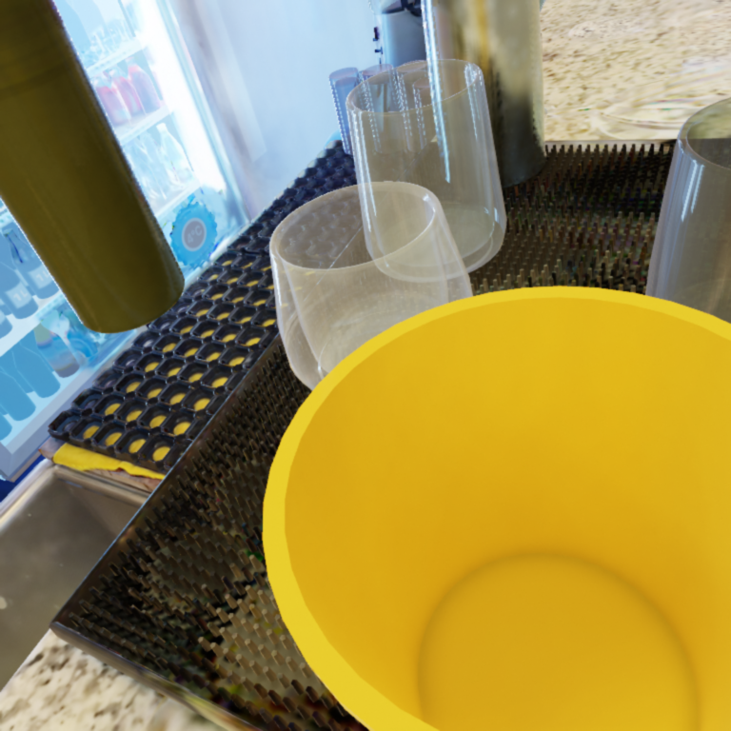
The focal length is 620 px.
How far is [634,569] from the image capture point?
8.40 inches

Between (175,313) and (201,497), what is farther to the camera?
(175,313)

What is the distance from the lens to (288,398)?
34.6 cm

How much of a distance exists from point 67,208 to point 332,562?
25.0 cm

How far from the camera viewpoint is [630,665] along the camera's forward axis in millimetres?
200

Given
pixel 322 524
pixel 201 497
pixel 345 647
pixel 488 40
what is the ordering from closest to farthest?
pixel 345 647 < pixel 322 524 < pixel 201 497 < pixel 488 40

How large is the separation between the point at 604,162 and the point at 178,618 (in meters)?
0.415

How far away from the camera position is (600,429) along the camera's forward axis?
0.188m

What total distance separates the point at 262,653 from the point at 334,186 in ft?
3.252

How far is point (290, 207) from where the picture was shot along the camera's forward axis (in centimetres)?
109.8

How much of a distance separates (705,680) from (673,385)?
3.67 inches

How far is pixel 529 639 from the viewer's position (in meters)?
0.213

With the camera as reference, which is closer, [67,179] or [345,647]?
[345,647]

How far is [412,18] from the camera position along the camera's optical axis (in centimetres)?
118.8

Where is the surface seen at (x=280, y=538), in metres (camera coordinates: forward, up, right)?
(0.130, -0.036, -0.018)

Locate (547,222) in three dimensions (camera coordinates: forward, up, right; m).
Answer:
(0.413, 0.096, 0.122)

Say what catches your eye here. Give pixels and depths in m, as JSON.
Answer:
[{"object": "black drying mat", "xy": [96, 414], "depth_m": 0.777}]

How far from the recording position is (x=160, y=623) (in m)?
0.257
